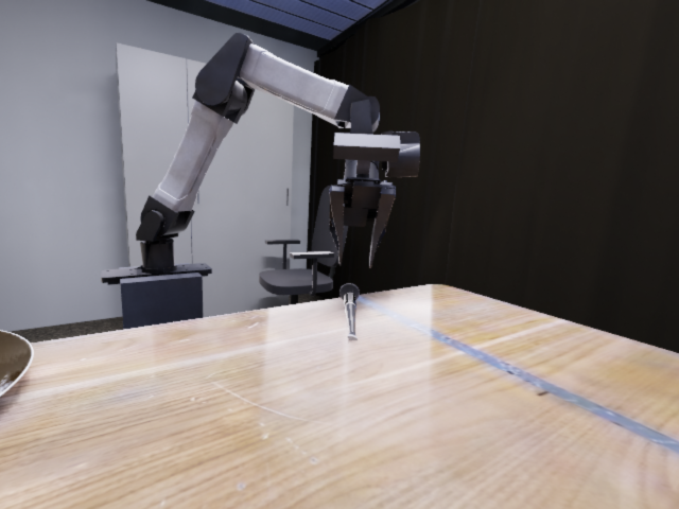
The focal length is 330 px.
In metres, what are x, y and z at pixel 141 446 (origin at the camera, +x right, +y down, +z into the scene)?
(-0.127, 0.123, 0.200)

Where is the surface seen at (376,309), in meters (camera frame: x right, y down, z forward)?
(0.052, 0.081, 0.495)

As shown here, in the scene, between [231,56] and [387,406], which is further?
[231,56]

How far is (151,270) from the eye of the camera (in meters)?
0.612

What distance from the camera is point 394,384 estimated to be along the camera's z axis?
11.67 inches

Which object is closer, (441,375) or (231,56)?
(441,375)

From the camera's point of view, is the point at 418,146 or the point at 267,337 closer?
the point at 267,337

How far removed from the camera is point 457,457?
0.218m

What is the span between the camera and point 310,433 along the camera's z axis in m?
0.227

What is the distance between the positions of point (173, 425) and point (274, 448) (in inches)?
2.94

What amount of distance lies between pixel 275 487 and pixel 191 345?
0.203 metres

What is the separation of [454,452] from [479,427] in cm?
3.7

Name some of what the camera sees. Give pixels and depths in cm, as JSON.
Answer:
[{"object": "black makeup brush", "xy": [345, 292], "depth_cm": 50.2}]

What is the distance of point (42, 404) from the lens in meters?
0.230

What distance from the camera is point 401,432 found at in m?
0.236

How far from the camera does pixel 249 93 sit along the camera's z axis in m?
0.607

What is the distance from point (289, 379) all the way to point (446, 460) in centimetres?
13.8

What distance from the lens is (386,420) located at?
9.74 inches
